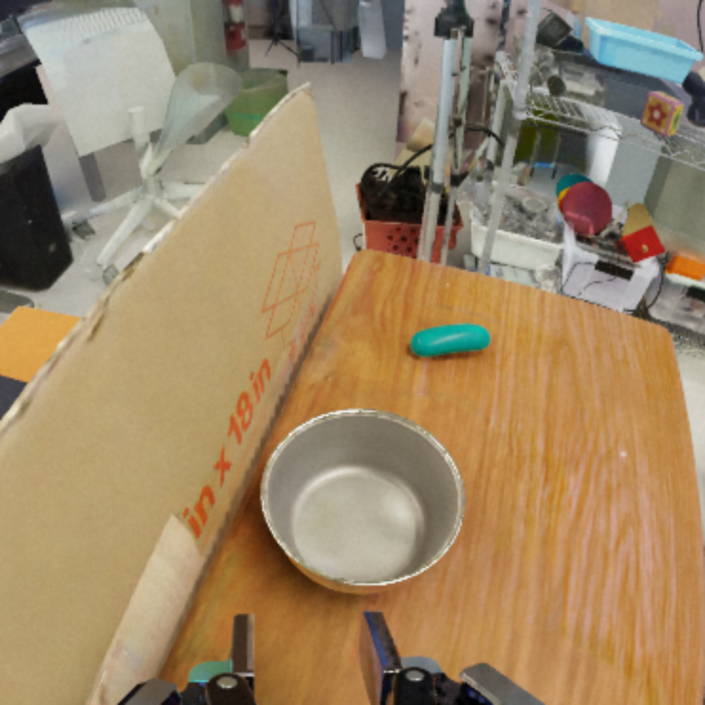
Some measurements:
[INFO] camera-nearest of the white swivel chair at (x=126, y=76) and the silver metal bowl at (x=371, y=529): silver metal bowl
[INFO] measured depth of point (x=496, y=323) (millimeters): 498
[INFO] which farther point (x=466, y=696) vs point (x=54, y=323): point (x=54, y=323)
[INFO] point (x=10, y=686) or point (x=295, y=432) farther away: point (x=295, y=432)
